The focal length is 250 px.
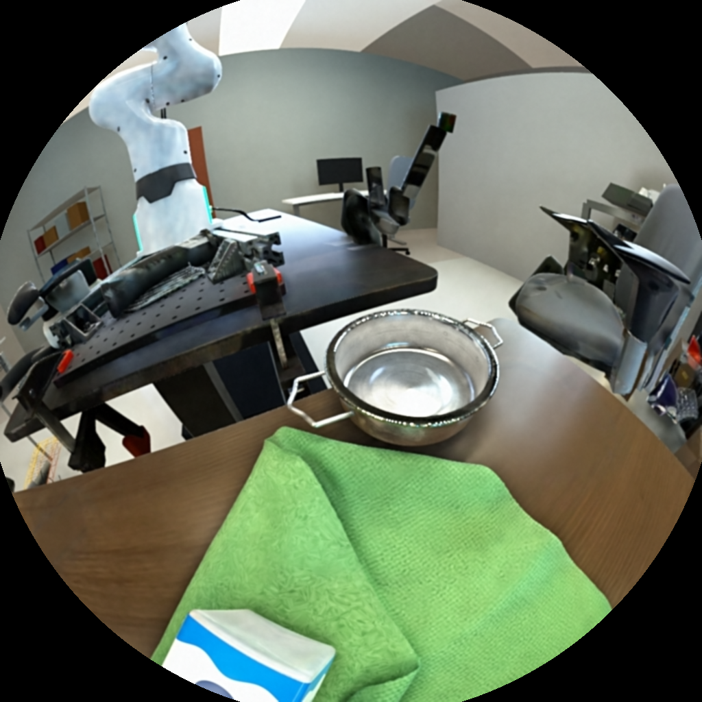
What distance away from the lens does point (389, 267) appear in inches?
10.59

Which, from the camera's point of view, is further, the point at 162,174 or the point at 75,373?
the point at 162,174

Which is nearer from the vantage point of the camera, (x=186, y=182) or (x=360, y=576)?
(x=360, y=576)

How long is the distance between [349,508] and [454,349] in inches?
4.88

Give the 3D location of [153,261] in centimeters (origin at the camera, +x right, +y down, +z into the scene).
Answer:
(-24.4, -11.0, 23.3)

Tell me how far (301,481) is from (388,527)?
43mm

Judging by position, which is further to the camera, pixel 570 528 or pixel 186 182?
pixel 186 182

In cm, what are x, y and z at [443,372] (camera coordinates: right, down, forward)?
(6.3, 1.5, 16.6)

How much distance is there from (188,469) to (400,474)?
11.9cm

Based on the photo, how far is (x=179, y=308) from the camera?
210 millimetres

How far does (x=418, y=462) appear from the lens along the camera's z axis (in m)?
0.103

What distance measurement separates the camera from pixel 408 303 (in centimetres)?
176.8

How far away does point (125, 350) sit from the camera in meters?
0.174

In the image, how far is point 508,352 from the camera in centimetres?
17.9

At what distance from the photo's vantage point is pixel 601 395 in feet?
0.419

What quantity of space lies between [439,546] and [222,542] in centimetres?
9.3

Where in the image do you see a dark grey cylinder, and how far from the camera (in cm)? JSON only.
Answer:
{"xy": [140, 281], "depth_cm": 22.2}

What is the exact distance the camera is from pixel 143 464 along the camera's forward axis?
11.4 centimetres

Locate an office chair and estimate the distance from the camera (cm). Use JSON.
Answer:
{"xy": [612, 349], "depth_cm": 41.2}

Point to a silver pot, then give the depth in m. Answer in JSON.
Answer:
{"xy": [408, 373], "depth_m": 0.168}
